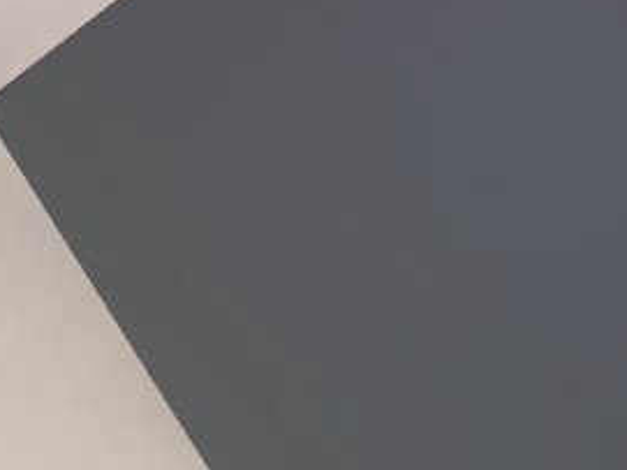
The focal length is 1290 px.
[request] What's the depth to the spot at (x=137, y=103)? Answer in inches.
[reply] 7.1 inches
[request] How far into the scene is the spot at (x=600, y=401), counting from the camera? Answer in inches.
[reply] 6.2 inches
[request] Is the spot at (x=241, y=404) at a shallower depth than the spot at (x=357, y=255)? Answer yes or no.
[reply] no
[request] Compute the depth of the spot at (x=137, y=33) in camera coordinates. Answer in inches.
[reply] 6.9 inches
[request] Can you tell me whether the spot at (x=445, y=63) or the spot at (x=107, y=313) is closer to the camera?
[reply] the spot at (x=445, y=63)
